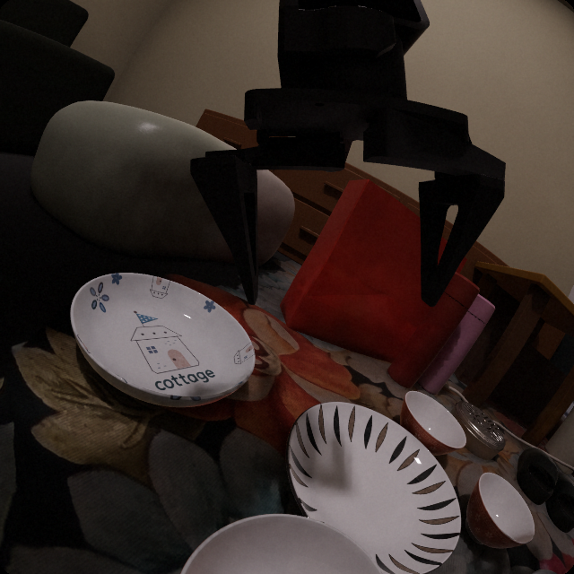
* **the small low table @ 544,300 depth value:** 17.3 inches.
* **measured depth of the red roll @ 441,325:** 16.6 inches.
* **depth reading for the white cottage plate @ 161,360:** 9.1 inches.
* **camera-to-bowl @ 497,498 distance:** 7.7 inches.
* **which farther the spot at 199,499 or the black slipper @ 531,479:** The black slipper @ 531,479.
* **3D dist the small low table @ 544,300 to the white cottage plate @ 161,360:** 29.3 inches.
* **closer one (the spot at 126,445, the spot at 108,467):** The spot at 108,467.
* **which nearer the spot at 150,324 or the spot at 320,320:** The spot at 150,324.
